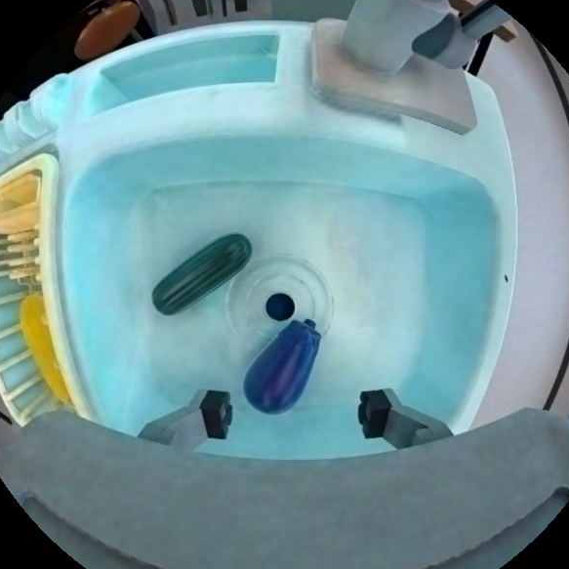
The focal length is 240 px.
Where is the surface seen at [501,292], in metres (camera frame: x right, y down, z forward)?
(0.116, 0.004, 0.092)

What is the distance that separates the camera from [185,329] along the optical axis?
0.479 ft

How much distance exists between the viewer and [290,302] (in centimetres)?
16.9

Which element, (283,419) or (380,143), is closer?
(380,143)

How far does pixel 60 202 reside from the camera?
73mm

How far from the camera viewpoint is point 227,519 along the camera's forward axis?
0.107 feet

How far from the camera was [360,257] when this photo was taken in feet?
0.473

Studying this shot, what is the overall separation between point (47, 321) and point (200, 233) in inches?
3.96

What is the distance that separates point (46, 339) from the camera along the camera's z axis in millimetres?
102

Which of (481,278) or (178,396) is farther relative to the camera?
(178,396)

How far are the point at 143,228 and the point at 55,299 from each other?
0.073 meters

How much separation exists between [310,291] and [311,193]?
0.195ft

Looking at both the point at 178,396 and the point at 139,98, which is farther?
the point at 178,396

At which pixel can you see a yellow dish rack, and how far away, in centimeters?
(41, 208), 6.6 centimeters

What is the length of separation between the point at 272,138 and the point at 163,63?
81 mm

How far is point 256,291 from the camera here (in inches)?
5.78

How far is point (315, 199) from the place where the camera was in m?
0.136

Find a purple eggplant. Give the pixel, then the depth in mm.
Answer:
(287, 380), 119 mm

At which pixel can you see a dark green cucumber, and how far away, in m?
[189,291], 0.118 m

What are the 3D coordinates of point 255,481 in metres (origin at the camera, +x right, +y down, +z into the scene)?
(-0.008, 0.048, 0.044)

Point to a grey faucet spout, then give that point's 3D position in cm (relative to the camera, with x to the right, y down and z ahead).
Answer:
(379, 30), at (3.0, -8.4, 4.2)
